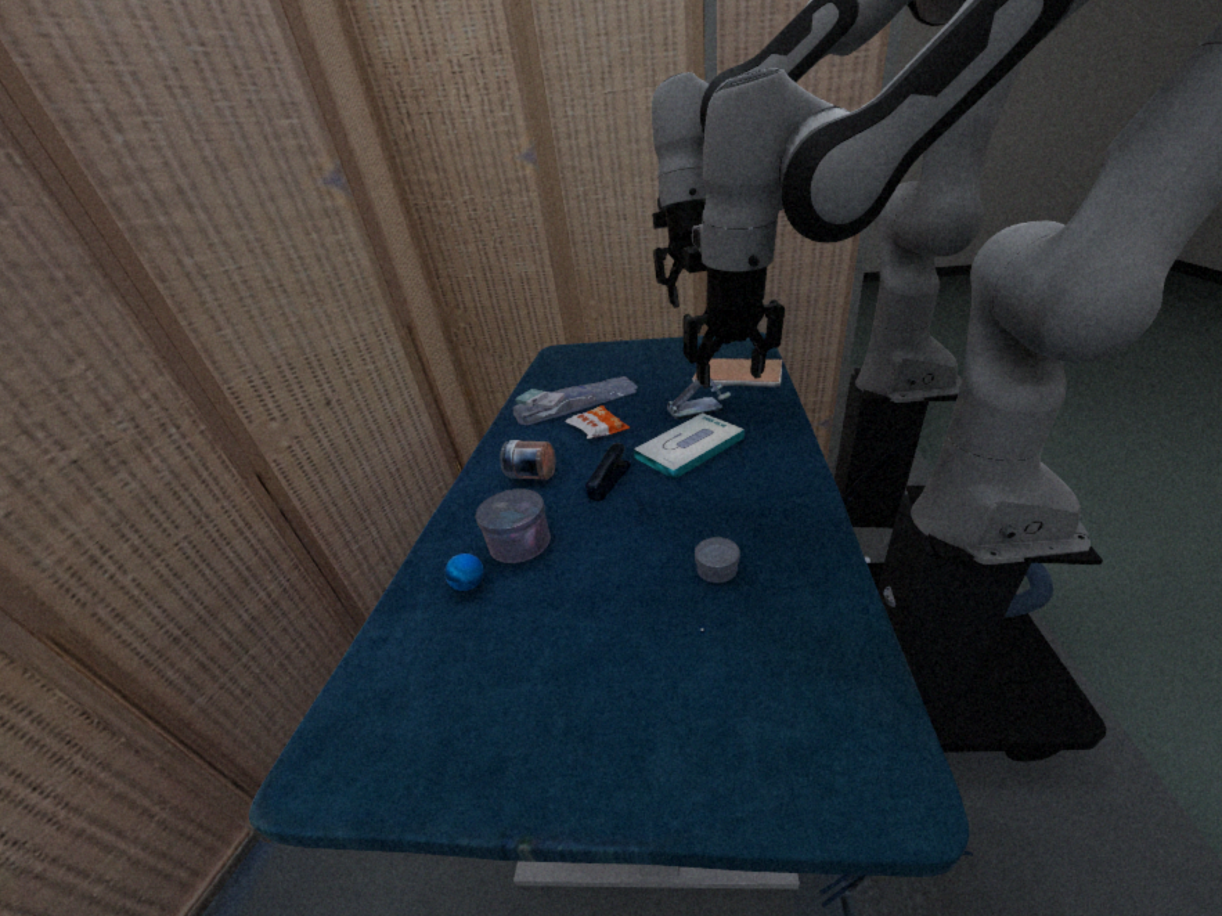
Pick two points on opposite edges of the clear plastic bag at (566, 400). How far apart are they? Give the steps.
True span: about 30.3 cm
Endpoints: (514, 416), (630, 381)
Apparent span = sqrt((630 - 514)^2 + (416 - 381)^2) = 121 px
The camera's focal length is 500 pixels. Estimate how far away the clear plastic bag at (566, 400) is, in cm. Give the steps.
Depth = focal length * true span / apparent span = 500 * 30.3 / 121 = 125.2 cm
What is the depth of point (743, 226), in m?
0.562
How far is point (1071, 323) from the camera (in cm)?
47.0
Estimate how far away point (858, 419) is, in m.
1.138
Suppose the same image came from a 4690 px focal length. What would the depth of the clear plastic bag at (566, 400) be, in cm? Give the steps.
Depth = focal length * true span / apparent span = 4690 * 30.3 / 121 = 1174.4 cm
